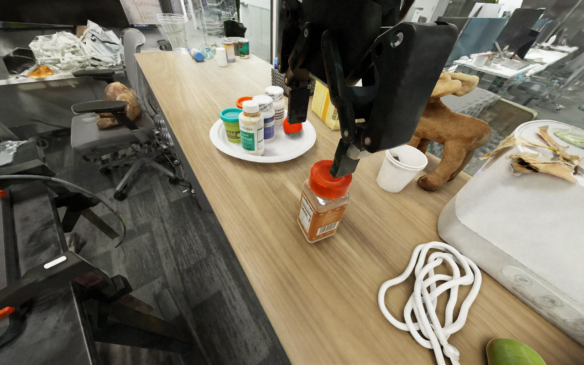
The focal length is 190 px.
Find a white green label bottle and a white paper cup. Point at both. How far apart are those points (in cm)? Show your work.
White green label bottle: pixel (253, 138), depth ≈ 34.0 cm
White paper cup: pixel (393, 180), depth ≈ 31.7 cm
Difference across the image ≈ 24.6 cm
Depth difference = 34.0 - 31.7 = 2.3 cm
Total distance = sqrt(difference across the image^2 + depth difference^2) = sqrt(24.6^2 + 2.3^2) = 24.7 cm
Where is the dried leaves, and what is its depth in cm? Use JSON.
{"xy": [565, 159], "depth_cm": 17.2}
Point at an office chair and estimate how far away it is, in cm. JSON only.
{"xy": [84, 131], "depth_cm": 128.6}
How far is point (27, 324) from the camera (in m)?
0.22
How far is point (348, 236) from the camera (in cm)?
27.0
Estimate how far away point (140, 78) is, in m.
1.25
